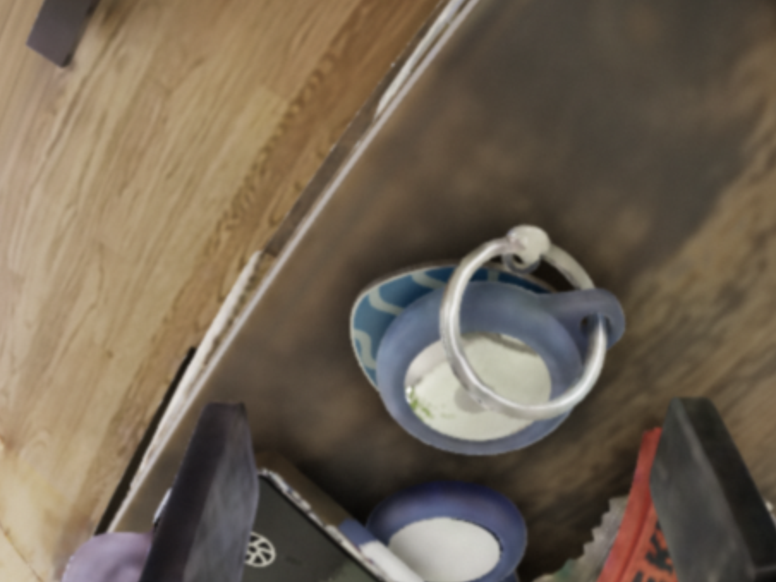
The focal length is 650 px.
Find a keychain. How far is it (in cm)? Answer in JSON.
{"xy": [462, 361], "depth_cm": 9.6}
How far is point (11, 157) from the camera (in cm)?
87.0
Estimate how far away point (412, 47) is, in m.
0.691
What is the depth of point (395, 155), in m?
0.104
